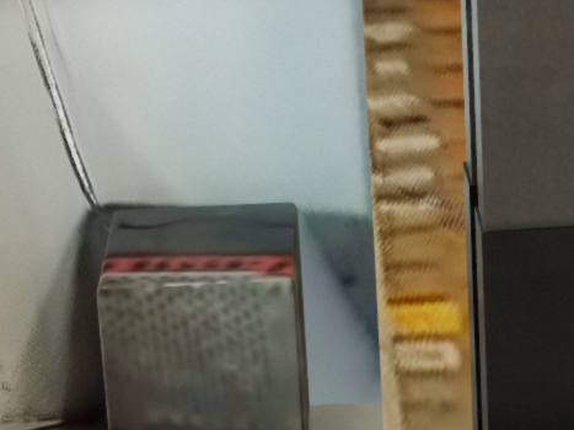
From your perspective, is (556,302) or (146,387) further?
(146,387)

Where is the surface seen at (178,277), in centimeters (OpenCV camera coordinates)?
(-10.8, 6.2, 272.5)

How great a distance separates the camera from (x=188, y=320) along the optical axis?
2721 millimetres

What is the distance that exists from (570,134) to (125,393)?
1.039m

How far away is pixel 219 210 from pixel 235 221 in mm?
40

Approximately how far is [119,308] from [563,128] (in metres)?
0.995

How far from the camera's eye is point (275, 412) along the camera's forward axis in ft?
9.040

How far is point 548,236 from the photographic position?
5.981 feet

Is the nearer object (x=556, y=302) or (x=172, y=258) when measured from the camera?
(x=556, y=302)

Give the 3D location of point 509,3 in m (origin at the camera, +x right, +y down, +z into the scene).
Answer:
(0.145, -0.138, 1.768)

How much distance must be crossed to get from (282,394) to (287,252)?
146 millimetres

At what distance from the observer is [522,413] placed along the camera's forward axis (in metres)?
1.868

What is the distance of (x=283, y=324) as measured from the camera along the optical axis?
8.929 ft

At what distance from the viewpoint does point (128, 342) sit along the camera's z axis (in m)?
2.730

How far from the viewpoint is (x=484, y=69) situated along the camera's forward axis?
178.3 centimetres

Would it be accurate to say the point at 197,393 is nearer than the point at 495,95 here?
No

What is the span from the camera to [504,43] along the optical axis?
177.7cm

